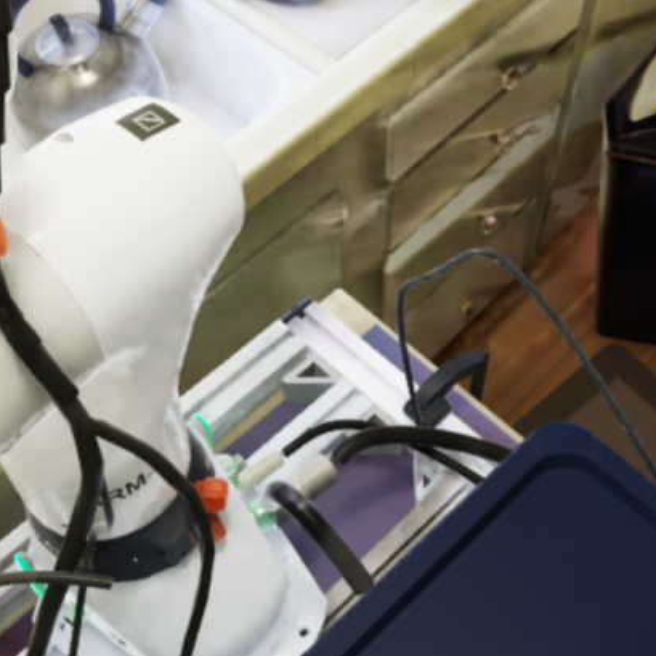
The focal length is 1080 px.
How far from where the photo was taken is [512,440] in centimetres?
93.4

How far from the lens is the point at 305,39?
122.1 centimetres

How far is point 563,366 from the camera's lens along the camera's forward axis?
204.6 centimetres

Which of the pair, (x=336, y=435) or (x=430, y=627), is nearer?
(x=430, y=627)

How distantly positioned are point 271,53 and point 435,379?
521mm

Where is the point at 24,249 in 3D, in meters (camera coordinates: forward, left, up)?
(0.508, 0.140, 0.036)

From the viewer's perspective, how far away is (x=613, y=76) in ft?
5.857

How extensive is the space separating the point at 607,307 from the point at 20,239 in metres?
1.593

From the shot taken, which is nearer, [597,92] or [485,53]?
[485,53]

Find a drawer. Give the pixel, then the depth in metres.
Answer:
[494,56], 1.365 metres

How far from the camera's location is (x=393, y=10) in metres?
1.244

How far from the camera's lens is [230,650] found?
73.7 cm

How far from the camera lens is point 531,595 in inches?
26.97

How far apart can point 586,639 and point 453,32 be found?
0.788 meters

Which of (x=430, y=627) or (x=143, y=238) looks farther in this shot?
(x=430, y=627)

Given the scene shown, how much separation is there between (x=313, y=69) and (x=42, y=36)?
326mm

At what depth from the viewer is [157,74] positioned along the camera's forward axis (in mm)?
1323

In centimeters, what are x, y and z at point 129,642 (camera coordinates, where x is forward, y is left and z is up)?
(73.5, 13.1, -20.7)
